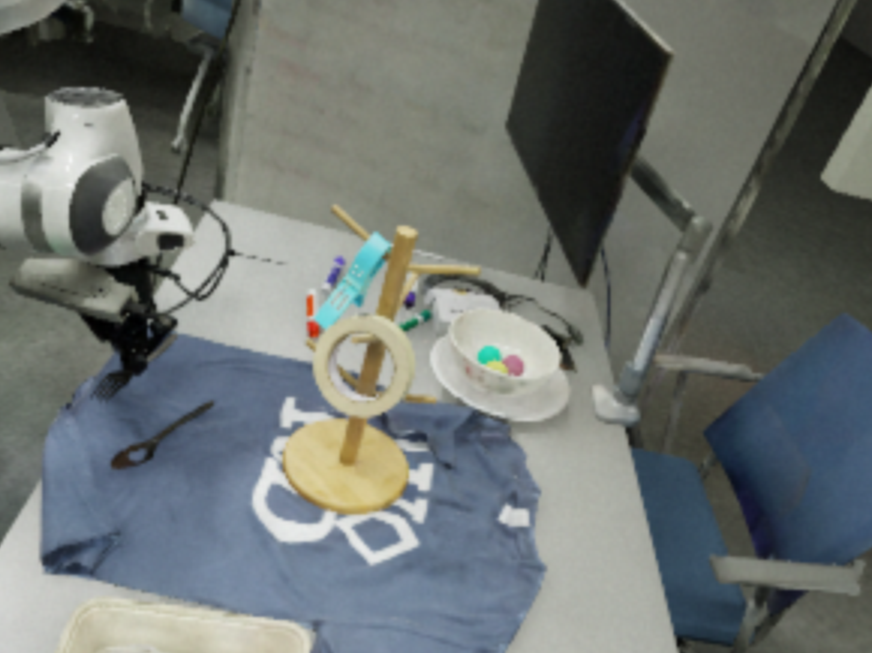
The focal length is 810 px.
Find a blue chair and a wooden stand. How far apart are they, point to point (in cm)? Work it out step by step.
Blue chair: pixel (849, 425), depth ~ 144.1 cm
Wooden stand: pixel (326, 467), depth ~ 102.9 cm
Gap in the image plane ~ 86.9 cm
Depth gap = 144.1 - 102.9 = 41.2 cm
Total distance = sqrt(gap in the image plane**2 + depth gap**2) = sqrt(86.9**2 + 41.2**2) = 96.2 cm
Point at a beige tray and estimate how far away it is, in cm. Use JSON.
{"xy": [278, 642], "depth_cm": 79.9}
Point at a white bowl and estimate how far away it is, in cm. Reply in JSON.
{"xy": [524, 338], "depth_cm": 132.7}
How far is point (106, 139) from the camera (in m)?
0.801
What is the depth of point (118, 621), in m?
0.773
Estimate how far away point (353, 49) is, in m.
1.904
